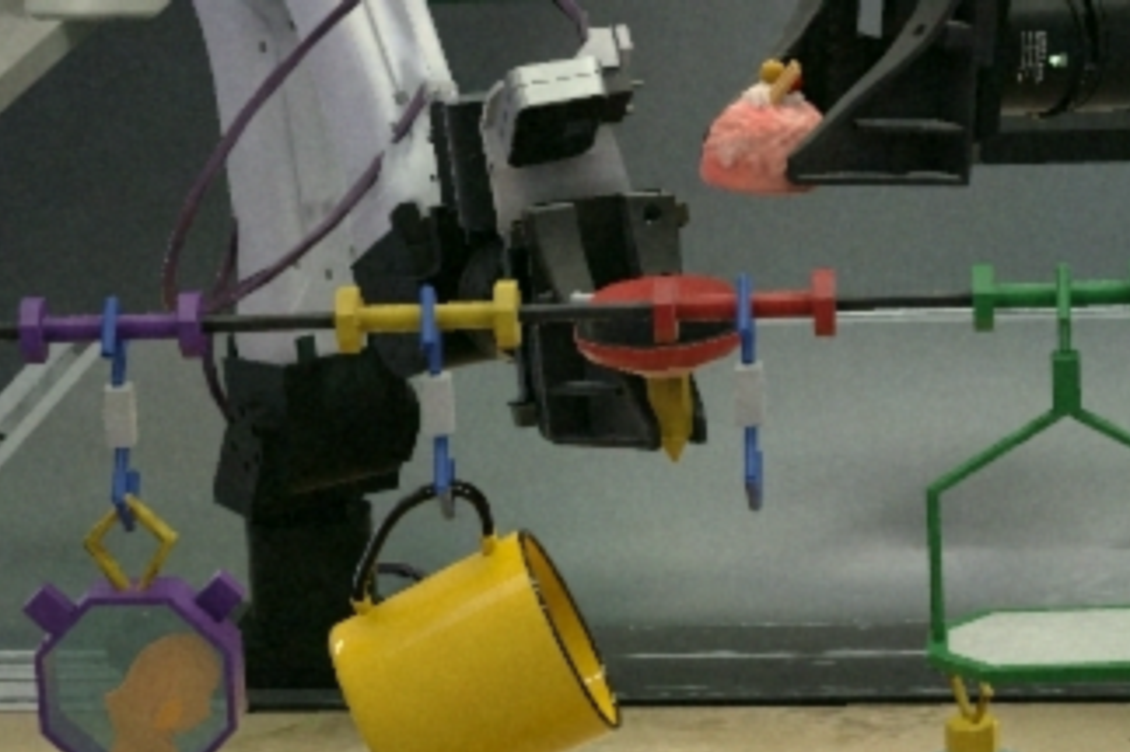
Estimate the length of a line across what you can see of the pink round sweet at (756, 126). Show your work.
Actual span ≈ 4.0 cm
Endpoints: (714, 125), (811, 129)
Span in pixels = √((811 - 714)² + (129 - 125)²) = 97 px
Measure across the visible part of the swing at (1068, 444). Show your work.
Actual span ≈ 16.3 cm
Endpoints: (1063, 263), (1076, 681)
Span in pixels = √((1076 - 1063)² + (681 - 263)²) = 418 px
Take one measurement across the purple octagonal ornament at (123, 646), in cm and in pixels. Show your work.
Actual span ≈ 9.5 cm
Endpoints: (45, 581), (230, 735)
Span in pixels = √((230 - 45)² + (735 - 581)²) = 241 px
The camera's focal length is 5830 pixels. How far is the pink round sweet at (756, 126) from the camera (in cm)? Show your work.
Distance = focal length × actual span / span in pixels = 5830 × 4.0 / 97 = 240.4 cm
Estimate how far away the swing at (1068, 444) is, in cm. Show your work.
Distance = focal length × actual span / span in pixels = 5830 × 16.3 / 418 = 227.3 cm
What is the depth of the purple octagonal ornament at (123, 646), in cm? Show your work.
Distance = focal length × actual span / span in pixels = 5830 × 9.5 / 241 = 229.8 cm
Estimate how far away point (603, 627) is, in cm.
288.2
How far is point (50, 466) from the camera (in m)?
3.226
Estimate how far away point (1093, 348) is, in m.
3.377
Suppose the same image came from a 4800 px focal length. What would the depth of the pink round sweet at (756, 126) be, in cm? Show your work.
Distance = focal length × actual span / span in pixels = 4800 × 4.0 / 97 = 197.9 cm
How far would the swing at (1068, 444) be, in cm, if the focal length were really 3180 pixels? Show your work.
Distance = focal length × actual span / span in pixels = 3180 × 16.3 / 418 = 124.0 cm
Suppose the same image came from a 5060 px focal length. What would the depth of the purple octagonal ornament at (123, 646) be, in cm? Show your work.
Distance = focal length × actual span / span in pixels = 5060 × 9.5 / 241 = 199.5 cm
